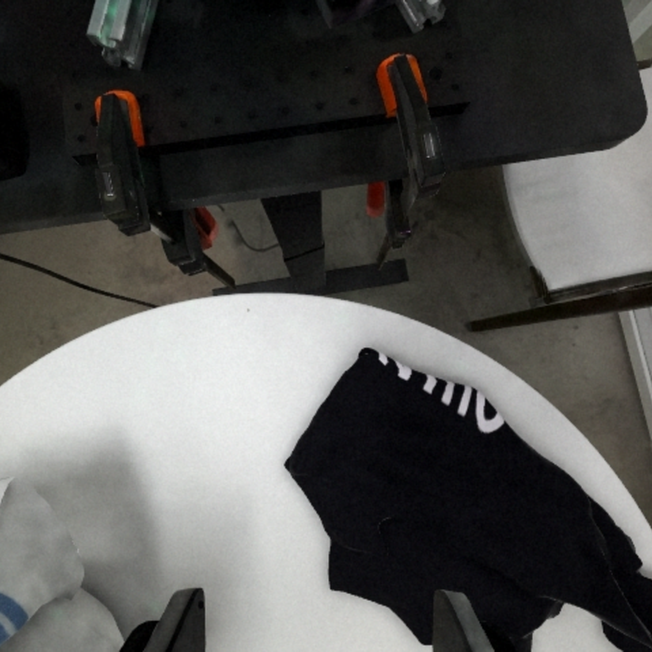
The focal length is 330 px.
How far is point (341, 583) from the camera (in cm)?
32.9
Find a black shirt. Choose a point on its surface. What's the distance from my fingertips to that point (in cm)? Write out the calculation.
Where the fingertips would meet: pixel (318, 605), depth ≈ 8.9 cm
Black shirt: pixel (533, 550), depth ≈ 30.1 cm
Ahead = object depth − fingertip depth = 30.1 − 8.9 = 21.2 cm
Right of the fingertips ≈ 19.1 cm
Down from the fingertips ≈ 12.9 cm
Total distance = √(ahead² + right² + down²) = √(21.2² + 19.1² + 12.9²) = 31.3 cm
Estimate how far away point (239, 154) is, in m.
0.26
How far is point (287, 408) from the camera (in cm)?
35.4
